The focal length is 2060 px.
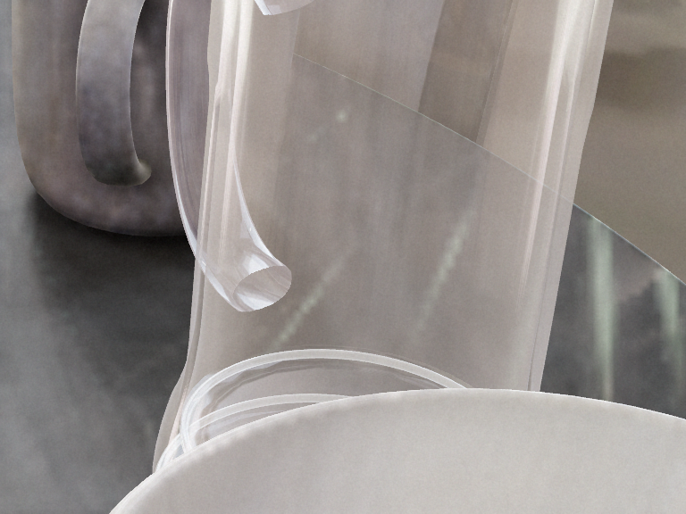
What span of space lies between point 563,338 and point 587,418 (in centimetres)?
19.1

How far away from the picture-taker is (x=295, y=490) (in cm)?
39.6

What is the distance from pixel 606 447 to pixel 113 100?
20.2 cm

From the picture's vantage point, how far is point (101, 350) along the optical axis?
0.560 m

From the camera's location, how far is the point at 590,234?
66.0 centimetres

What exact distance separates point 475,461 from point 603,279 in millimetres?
233

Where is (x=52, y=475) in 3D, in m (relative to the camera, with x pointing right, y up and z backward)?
(-0.071, -0.053, -0.504)

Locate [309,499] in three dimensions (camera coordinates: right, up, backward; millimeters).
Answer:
(-6, -47, -399)

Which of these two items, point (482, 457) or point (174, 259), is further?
point (174, 259)

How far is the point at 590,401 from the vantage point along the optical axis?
0.406m

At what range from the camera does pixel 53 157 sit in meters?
0.610

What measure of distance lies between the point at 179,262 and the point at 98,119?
2.71 inches

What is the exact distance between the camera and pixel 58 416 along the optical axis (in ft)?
1.733

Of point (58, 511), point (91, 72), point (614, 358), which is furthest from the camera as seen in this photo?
point (614, 358)

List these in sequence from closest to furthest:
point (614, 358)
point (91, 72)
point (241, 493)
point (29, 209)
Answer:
point (241, 493), point (91, 72), point (614, 358), point (29, 209)

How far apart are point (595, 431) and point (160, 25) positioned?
0.735ft

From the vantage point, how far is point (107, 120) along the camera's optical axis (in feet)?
1.827

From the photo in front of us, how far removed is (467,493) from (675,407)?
0.172 meters

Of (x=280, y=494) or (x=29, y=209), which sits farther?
(x=29, y=209)

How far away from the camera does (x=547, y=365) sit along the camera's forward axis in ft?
1.906

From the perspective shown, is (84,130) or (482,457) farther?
(84,130)

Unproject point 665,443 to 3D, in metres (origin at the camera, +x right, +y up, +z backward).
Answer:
(0.063, -0.036, -0.403)

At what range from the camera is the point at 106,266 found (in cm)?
60.3
